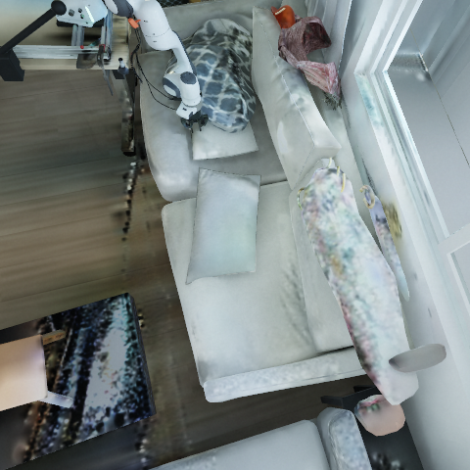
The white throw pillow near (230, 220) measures 0.3 m across.
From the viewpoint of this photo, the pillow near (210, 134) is 2.1 m away.
